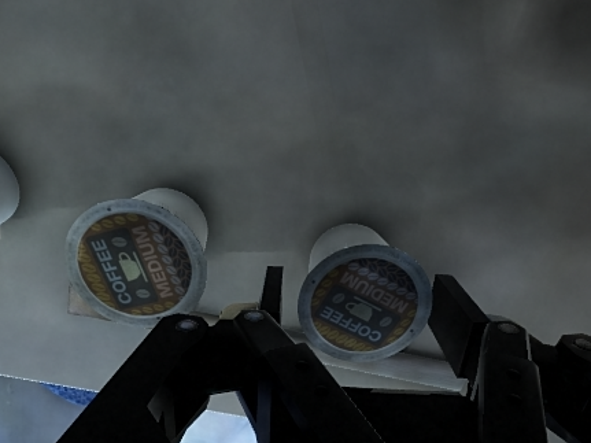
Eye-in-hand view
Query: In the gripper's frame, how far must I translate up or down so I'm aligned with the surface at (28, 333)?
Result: down by 4.1 centimeters
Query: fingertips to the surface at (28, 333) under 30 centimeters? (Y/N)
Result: Y
